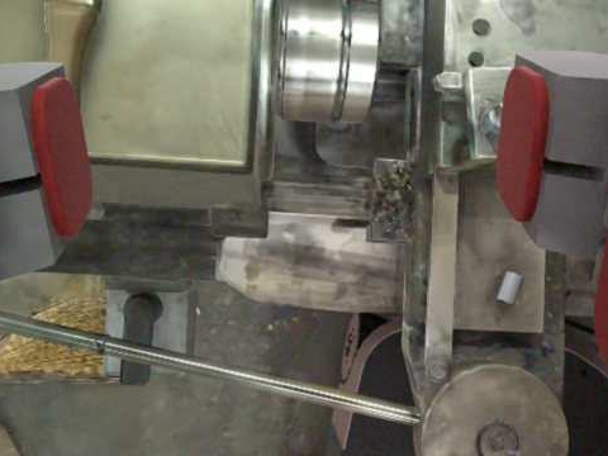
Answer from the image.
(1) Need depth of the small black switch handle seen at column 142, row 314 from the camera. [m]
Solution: 0.546 m
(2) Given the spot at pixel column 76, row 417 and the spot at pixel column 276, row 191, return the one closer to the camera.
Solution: The spot at pixel column 276, row 191
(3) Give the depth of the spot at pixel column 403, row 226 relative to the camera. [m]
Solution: 0.404 m
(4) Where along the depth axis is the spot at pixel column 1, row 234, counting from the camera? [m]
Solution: 0.106 m
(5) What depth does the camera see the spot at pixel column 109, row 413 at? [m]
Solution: 1.193 m
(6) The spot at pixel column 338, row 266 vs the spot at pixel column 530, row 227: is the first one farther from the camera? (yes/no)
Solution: Yes
